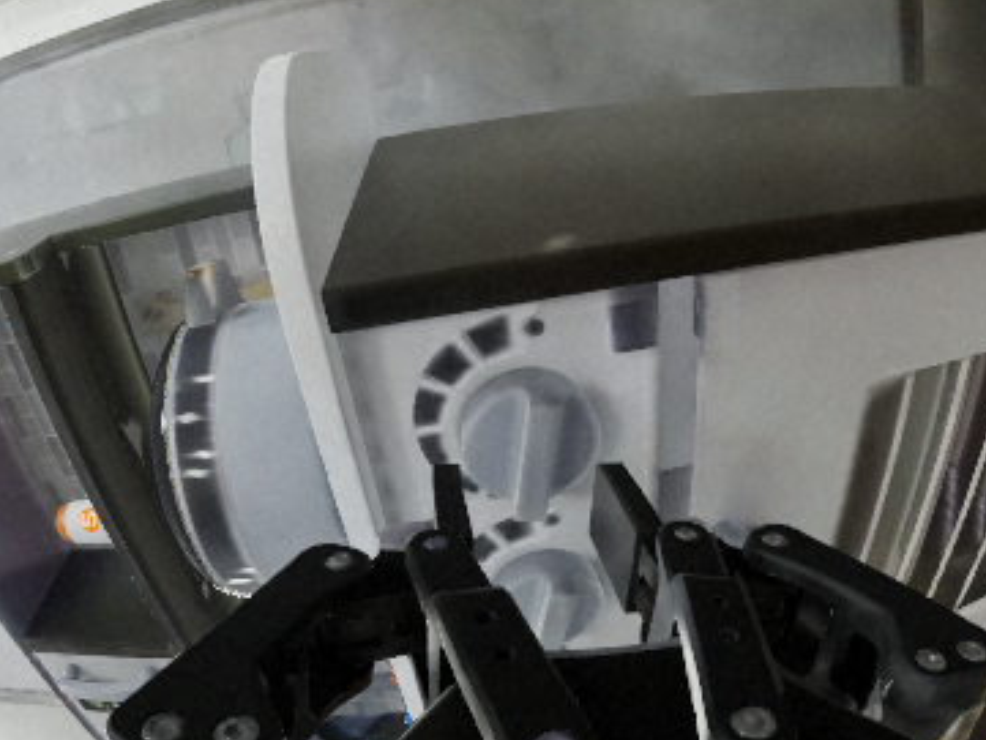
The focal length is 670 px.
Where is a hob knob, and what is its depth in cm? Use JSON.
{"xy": [553, 419], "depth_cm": 17.0}
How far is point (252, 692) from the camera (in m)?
0.078
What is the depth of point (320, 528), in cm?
21.9
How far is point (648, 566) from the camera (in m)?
0.124
